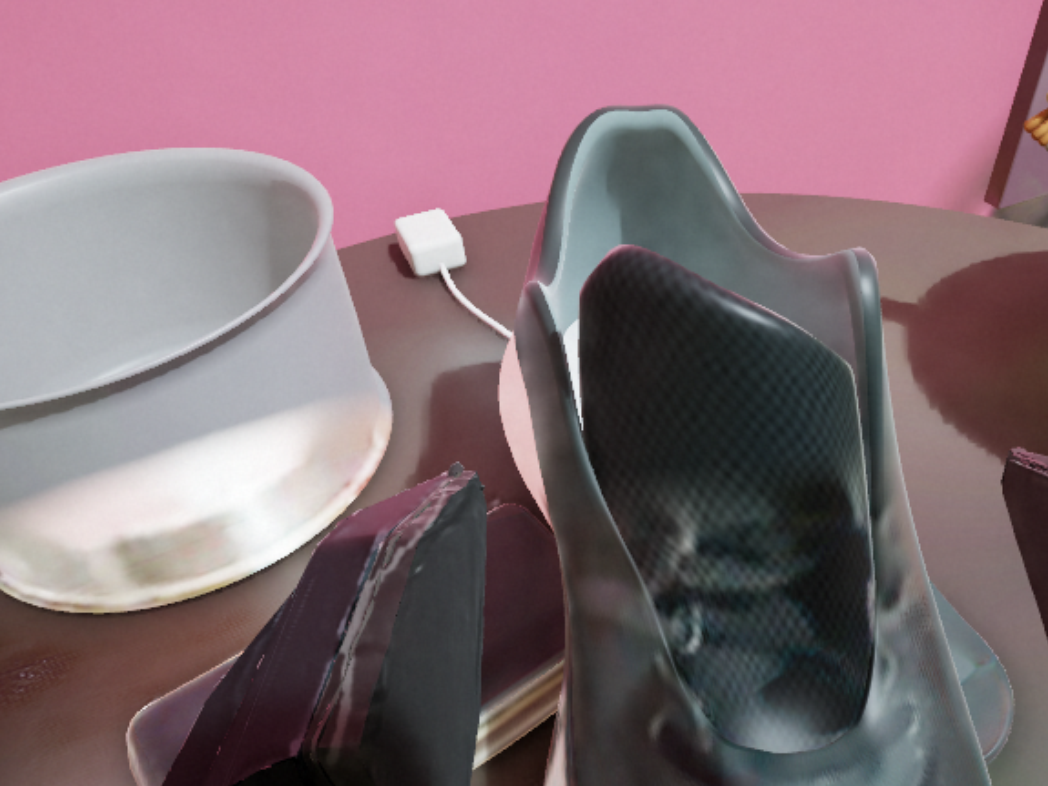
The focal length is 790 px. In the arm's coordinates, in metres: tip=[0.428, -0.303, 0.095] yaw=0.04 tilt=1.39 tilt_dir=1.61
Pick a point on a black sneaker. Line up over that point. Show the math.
Black sneaker: at (697, 746)
Where the gripper would land: (710, 742)
Gap right in the image ≈ -0.002 m
Gap up in the image ≈ -0.001 m
Image right, in the arm's axes = (cos(yaw), sin(yaw)) = (cos(0.04), sin(0.04)) = (0.999, 0.040)
Image up, in the arm's axes = (-sin(yaw), cos(yaw)) = (-0.040, 0.999)
Move = gap right · image right + gap up · image up = -0.002 · (0.999, 0.040) + (-0.001) · (-0.040, 0.999) = (-0.002, -0.001) m
Goal = tip + move = (0.428, -0.303) + (-0.002, -0.001) = (0.426, -0.304) m
Length of the move = √((-0.002)² + (-0.001)²) = 0.002 m
Lined up before moving (within 0.02 m)? 0.002 < 0.02, so yes
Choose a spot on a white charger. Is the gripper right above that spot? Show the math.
White charger: at (421, 241)
Where the gripper would land: (710, 742)
Gap right in the image ≈ -0.130 m
Gap up in the image ≈ 0.312 m
Image right, in the arm's axes = (cos(yaw), sin(yaw)) = (cos(0.04), sin(0.04)) = (0.999, 0.040)
Image up, in the arm's axes = (-sin(yaw), cos(yaw)) = (-0.040, 0.999)
Move = gap right · image right + gap up · image up = -0.130 · (0.999, 0.040) + 0.312 · (-0.040, 0.999) = (-0.142, 0.306) m
Goal = tip + move = (0.428, -0.303) + (-0.142, 0.306) = (0.286, 0.003) m
Length of the move = √((-0.142)² + 0.306²) = 0.337 m
Lined up (within 0.02 m)? 0.337 ≥ 0.02, so no
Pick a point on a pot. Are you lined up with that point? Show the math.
Pot: at (124, 422)
Where the gripper would land: (710, 742)
Gap right in the image ≈ -0.167 m
Gap up in the image ≈ 0.100 m
Image right, in the arm's axes = (cos(yaw), sin(yaw)) = (cos(0.04), sin(0.04)) = (0.999, 0.040)
Image up, in the arm's axes = (-sin(yaw), cos(yaw)) = (-0.040, 0.999)
Move = gap right · image right + gap up · image up = -0.167 · (0.999, 0.040) + 0.100 · (-0.040, 0.999) = (-0.171, 0.093) m
Goal = tip + move = (0.428, -0.303) + (-0.171, 0.093) = (0.257, -0.210) m
Length of the move = √((-0.171)² + 0.093²) = 0.195 m
Lined up (within 0.02 m)? 0.195 ≥ 0.02, so no
